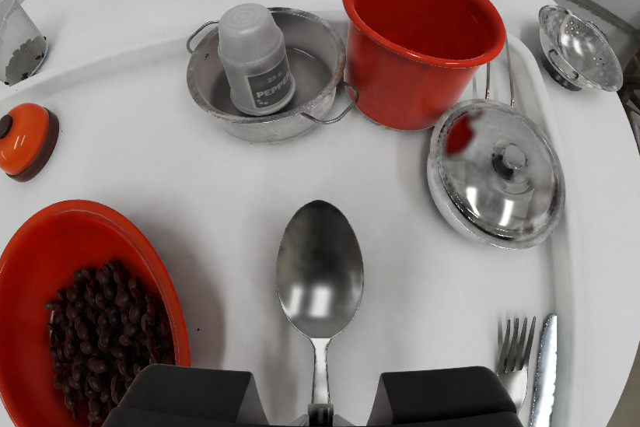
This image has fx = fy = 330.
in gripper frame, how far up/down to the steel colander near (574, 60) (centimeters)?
In gripper coordinates, the vertical correction needed to align with the steel colander near (574, 60) is 22.6 cm up.

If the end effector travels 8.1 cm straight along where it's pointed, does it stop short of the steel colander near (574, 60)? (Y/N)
Y.

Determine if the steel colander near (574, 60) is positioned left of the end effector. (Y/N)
N.

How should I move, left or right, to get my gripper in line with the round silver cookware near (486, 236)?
Aligning the TCP with the round silver cookware near (486, 236) requires a shift to the right.

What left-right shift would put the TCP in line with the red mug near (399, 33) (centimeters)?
The sideways correction needed to align the end effector with the red mug near (399, 33) is 5.7 cm right.

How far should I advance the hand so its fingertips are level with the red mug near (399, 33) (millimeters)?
To be level with the red mug near (399, 33), the gripper must still advance 142 mm.

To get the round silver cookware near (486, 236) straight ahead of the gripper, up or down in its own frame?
In the gripper's own frame, the vertical direction toward the round silver cookware near (486, 236) is up.

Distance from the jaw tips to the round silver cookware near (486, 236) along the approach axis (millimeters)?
Measured along the approach axis, the fingertips are short of the round silver cookware near (486, 236) by 57 mm.

